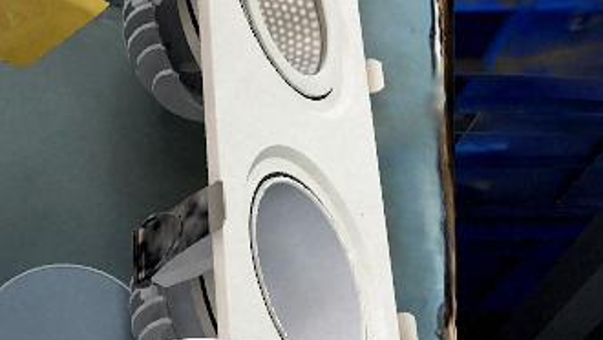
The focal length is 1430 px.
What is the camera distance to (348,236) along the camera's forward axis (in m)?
0.642

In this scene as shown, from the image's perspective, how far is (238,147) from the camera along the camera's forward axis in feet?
1.859

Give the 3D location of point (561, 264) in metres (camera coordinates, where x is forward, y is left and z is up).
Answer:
(1.145, -0.211, -0.076)

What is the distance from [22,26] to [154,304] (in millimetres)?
164

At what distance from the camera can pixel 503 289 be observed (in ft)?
5.134

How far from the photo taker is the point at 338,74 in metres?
0.697

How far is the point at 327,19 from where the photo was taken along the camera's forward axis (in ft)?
2.282

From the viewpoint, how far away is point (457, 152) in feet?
4.182

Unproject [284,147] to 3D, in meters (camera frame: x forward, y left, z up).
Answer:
(0.605, 0.007, 0.010)

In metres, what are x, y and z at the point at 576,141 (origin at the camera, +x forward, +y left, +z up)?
(1.287, -0.251, 0.026)

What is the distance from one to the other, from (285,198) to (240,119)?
57mm

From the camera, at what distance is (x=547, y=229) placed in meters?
1.423

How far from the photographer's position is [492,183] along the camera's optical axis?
1341 millimetres

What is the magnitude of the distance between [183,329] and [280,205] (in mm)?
75

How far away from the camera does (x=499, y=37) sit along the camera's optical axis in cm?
110.4
